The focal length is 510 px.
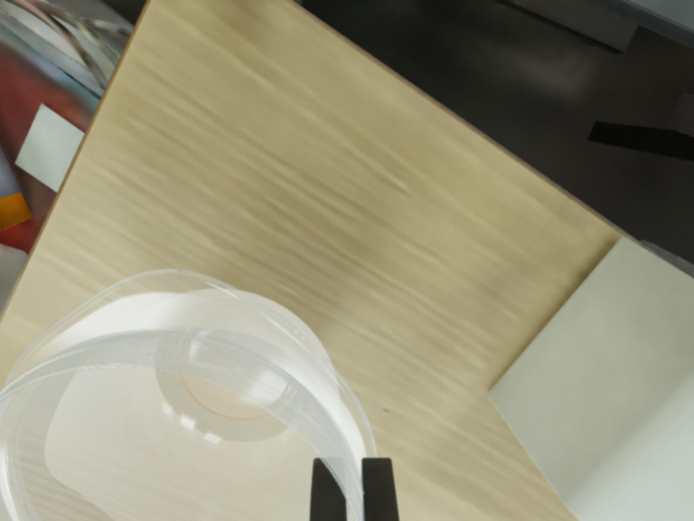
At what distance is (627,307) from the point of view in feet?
0.529

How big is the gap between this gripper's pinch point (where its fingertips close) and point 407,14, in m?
0.856

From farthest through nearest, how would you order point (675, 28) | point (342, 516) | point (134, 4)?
point (134, 4) → point (675, 28) → point (342, 516)

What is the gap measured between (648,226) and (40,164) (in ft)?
3.235

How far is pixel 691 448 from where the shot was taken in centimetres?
13.8

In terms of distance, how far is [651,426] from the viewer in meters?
0.141

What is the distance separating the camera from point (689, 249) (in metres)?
0.969

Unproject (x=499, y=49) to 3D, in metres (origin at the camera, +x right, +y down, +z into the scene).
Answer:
(0.256, -0.355, 0.853)

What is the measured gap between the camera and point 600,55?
2.817ft

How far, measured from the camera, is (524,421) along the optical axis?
17.6 centimetres

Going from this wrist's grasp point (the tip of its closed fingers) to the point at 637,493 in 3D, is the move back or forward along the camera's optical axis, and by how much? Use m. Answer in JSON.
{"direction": "forward", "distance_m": 0.025}

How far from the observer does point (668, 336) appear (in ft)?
0.482

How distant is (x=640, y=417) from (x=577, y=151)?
0.865m

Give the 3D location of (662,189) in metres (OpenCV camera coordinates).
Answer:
(0.577, -0.130, 0.932)

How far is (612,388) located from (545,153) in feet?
2.736

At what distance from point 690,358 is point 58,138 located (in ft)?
1.192

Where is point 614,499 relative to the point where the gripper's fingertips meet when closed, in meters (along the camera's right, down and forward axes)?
(0.075, 0.014, 0.027)

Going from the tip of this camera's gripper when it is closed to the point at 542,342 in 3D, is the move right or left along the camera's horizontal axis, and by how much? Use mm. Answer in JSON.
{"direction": "right", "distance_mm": 69}

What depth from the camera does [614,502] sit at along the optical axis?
145mm

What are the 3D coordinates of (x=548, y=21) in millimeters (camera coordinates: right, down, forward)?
(301, -358, 760)

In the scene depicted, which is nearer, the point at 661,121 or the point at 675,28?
the point at 675,28

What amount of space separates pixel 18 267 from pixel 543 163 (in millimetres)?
834

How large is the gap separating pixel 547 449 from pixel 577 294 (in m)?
0.054

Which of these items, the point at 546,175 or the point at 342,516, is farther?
the point at 546,175

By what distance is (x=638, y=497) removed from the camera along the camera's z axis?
144mm

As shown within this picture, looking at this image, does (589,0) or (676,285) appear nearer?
(676,285)

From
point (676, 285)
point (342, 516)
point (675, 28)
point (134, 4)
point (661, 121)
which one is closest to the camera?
point (342, 516)
